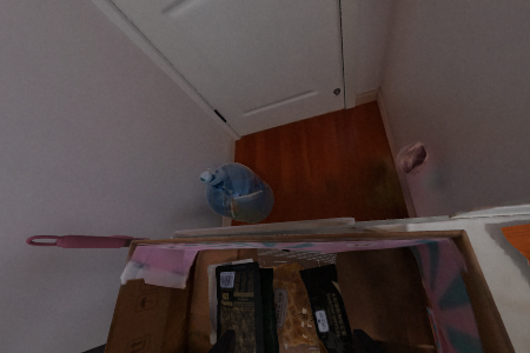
Prompt: Looking at the blue water bottle at pixel 239,202, how wide is it?
Response: Approximately 10.4 inches.

